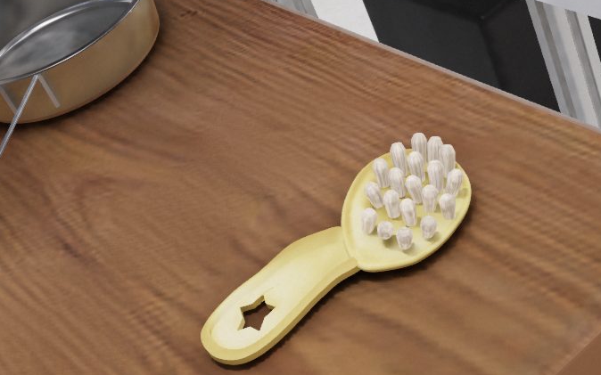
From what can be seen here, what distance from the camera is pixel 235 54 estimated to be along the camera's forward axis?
0.587m

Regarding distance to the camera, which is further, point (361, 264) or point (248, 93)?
point (248, 93)

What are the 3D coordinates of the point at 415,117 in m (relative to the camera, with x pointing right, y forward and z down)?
(0.042, 0.507, -0.026)

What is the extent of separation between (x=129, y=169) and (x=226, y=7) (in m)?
0.108

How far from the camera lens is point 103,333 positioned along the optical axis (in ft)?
1.566

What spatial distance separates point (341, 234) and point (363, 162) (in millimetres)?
48

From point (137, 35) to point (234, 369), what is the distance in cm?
20.7

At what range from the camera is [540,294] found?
41.7 cm

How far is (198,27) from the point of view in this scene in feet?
2.022

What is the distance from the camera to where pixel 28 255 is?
1.737ft

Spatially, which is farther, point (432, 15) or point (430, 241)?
point (432, 15)

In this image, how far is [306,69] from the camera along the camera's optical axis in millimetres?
558

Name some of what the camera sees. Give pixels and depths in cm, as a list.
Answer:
- metal pan (33, 43): 65.8 cm
- yellow hairbrush (433, 186): 44.7 cm

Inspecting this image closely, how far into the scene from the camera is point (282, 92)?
552 millimetres

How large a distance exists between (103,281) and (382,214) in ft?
0.357

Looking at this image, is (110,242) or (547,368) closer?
(547,368)

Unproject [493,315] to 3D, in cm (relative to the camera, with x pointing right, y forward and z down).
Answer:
(5.8, 41.7, 3.8)

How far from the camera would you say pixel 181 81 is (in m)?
0.586
